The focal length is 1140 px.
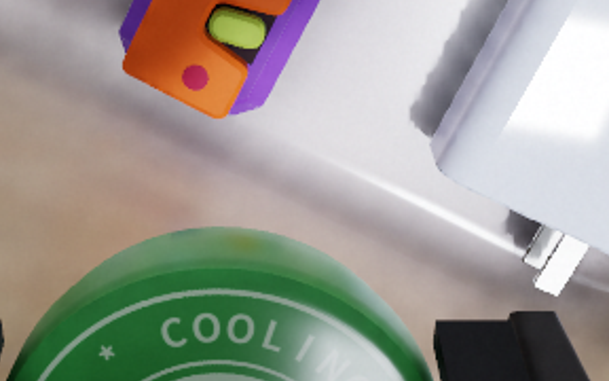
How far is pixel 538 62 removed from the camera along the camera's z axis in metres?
0.221

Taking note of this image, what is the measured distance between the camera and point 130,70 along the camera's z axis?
0.222 meters

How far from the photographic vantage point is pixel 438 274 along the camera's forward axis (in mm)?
252

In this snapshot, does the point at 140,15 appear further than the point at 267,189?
No

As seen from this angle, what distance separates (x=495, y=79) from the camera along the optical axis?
0.225m

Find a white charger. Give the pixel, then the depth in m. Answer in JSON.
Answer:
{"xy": [563, 56], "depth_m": 0.221}

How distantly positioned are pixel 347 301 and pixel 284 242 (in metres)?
0.013

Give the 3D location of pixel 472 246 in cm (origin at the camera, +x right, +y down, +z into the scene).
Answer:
(3.8, 1.3, 26.1)

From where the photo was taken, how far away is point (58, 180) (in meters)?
0.205

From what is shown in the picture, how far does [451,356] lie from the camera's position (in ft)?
0.359

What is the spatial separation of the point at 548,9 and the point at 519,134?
0.080ft

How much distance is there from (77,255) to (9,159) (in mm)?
28

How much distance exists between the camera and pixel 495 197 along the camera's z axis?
0.231 metres

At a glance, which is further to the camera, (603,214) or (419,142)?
(419,142)

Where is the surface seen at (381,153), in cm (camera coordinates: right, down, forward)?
(1.7, -0.8, 25.4)

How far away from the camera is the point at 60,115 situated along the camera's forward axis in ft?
0.750
